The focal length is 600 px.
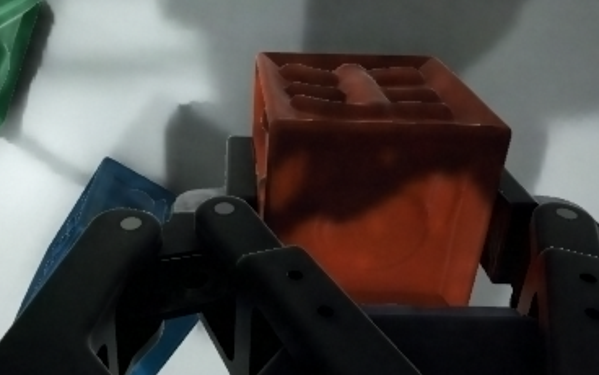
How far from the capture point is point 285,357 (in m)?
0.091

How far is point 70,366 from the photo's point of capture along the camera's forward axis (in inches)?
3.18

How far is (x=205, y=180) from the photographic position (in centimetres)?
24.5

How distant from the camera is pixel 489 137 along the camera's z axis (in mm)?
135

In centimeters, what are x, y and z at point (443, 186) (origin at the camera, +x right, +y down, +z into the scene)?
(3.2, 0.0, 14.3)

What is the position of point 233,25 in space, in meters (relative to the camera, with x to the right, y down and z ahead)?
(-0.024, -0.059, 0.216)

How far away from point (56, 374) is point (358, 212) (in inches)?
3.16

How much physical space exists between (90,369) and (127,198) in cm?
14.9

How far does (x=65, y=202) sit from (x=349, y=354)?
0.626 feet

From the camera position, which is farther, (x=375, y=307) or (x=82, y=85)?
(x=82, y=85)

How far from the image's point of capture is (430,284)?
0.517 ft

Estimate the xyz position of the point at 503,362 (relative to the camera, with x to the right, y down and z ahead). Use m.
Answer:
(0.029, 0.025, 0.094)

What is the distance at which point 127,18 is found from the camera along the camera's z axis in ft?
0.689

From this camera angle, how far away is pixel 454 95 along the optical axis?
15.6 centimetres

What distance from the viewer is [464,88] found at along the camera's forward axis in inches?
6.13

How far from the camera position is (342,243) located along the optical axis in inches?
5.76

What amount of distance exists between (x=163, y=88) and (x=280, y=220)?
0.106 metres

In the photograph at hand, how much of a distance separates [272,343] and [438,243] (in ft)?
0.202

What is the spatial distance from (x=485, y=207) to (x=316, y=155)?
4.1 centimetres
